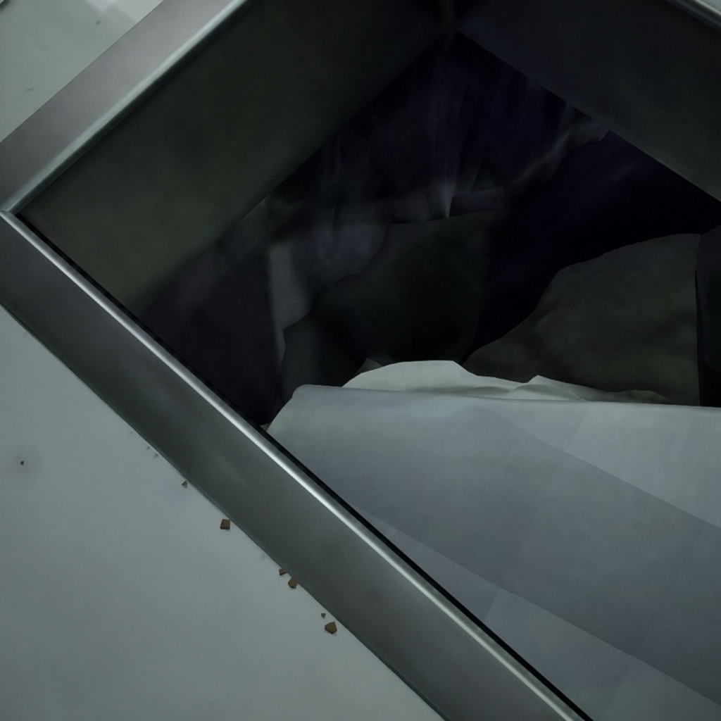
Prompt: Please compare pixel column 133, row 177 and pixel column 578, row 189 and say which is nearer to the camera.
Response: pixel column 133, row 177

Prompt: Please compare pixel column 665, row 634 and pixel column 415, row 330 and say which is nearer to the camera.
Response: pixel column 665, row 634

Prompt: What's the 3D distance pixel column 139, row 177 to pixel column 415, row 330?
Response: 26.4 cm

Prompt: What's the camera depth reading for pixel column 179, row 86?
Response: 36.9 cm

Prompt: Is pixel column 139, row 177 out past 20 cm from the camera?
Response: yes

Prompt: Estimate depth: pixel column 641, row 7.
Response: 36.0 cm

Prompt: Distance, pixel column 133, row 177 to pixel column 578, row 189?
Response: 35.7 cm

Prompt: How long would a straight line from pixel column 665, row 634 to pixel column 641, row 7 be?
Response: 18.4 cm

